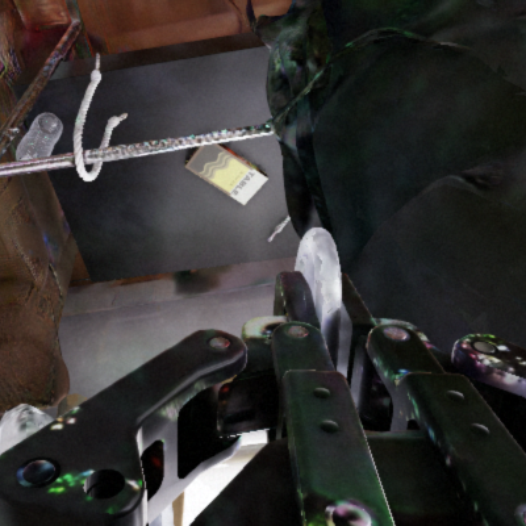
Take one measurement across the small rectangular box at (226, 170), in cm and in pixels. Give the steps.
Physical size ≈ 17.9 cm
Opposite edges: (195, 150), (257, 190)
Size in the image = √((257 − 195)² + (190 − 150)²) = 74 px
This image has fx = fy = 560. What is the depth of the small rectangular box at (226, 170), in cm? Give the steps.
Depth = focal length × physical size ÷ size in the image = 560 × 17.9 ÷ 74 = 135.5 cm
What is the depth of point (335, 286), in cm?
14.6
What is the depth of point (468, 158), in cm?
50.2
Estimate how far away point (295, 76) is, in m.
0.82
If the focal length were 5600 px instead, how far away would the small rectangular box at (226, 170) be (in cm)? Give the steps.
Depth = focal length × physical size ÷ size in the image = 5600 × 17.9 ÷ 74 = 1354.6 cm
